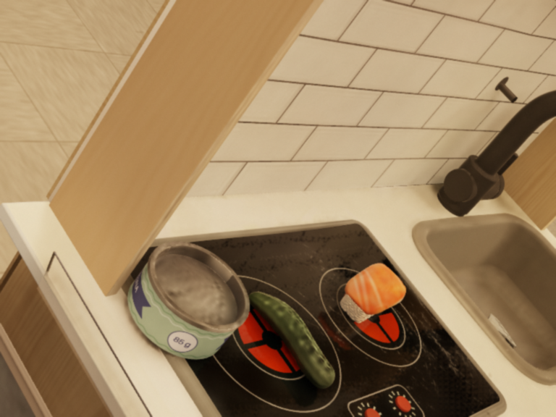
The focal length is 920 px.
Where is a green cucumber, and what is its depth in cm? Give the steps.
Pixel: (273, 316)
Edge pixels: (260, 291), (331, 384)
Size in pixels = √((331 - 260)² + (384 - 291)²) = 117 px
Real size ≈ 7.5 cm
Depth = focal length × real size / size in pixels = 920 × 7.5 / 117 = 59.0 cm
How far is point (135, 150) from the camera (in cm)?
50.8
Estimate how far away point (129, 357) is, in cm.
50.6
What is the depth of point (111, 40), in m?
2.234
